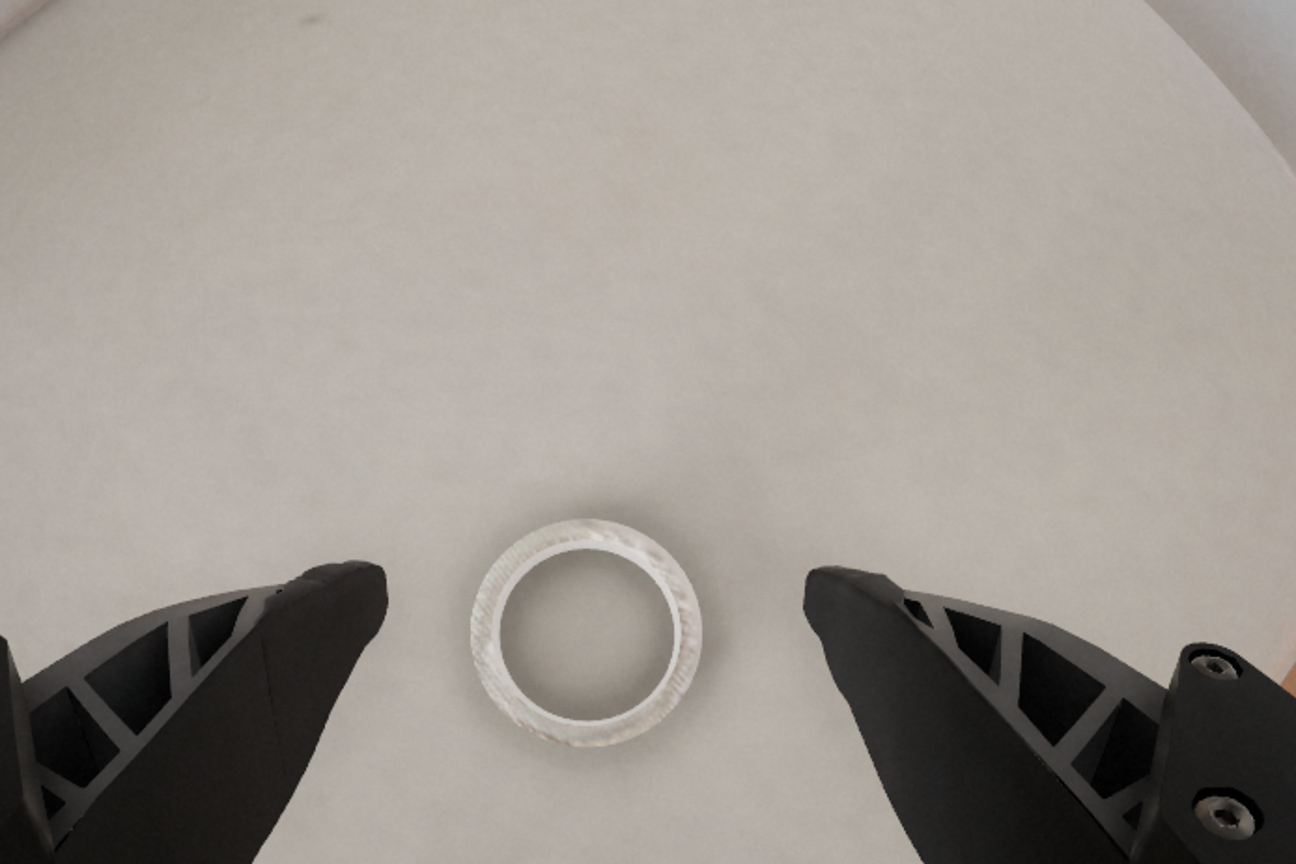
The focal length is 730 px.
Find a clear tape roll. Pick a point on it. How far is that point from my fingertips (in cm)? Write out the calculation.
Where the fingertips would meet: pixel (582, 619), depth ≈ 11.6 cm
Clear tape roll: pixel (617, 543), depth ≈ 14.4 cm
Forward = object depth − fingertip depth = 14.4 − 11.6 = 2.8 cm
Right of the fingertips ≈ 0.6 cm
Down from the fingertips ≈ -0.8 cm
Total distance = √(forward² + right² + down²) = √(2.8² + 0.6² + (-0.8)²) = 3.0 cm
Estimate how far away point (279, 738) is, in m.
0.077
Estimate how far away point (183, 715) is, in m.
0.057
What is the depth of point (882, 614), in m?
0.088
